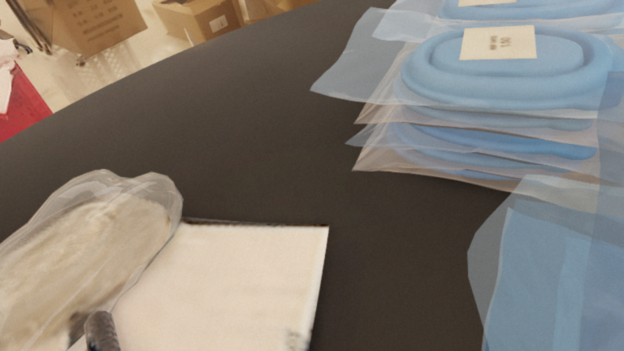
Q1. Could you estimate how far the bagged blue container at (565,84) is from the camera? (Unit: mm)
A1. 224 mm

Q2. From the camera's point of view, is point (215,342) or point (298,154) farther away?
A2. Point (298,154)

Q3. Give me the depth of point (176,239). (Unit: mm)
A3. 296 mm

